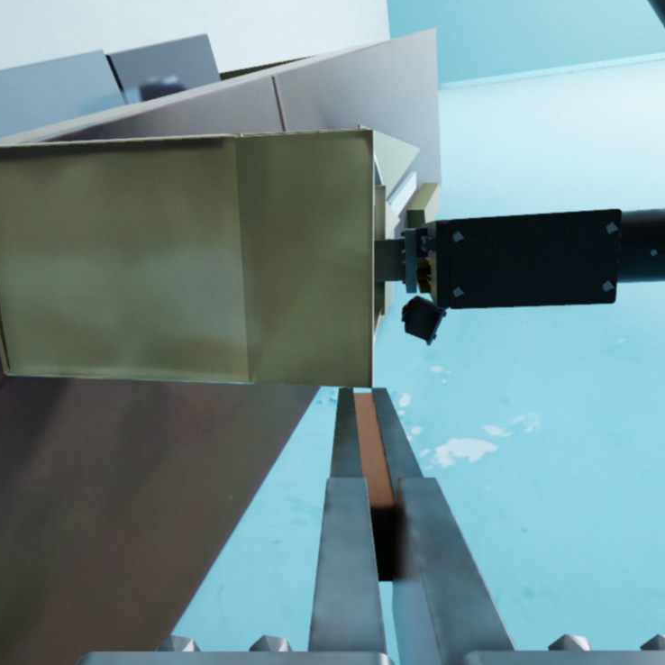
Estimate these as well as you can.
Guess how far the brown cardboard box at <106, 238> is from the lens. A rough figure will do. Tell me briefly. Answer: Close to 16 cm.
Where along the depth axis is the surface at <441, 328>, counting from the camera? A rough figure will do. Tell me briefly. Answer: Estimated at 76 cm.
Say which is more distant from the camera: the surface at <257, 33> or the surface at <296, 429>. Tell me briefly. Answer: My answer is the surface at <257, 33>.
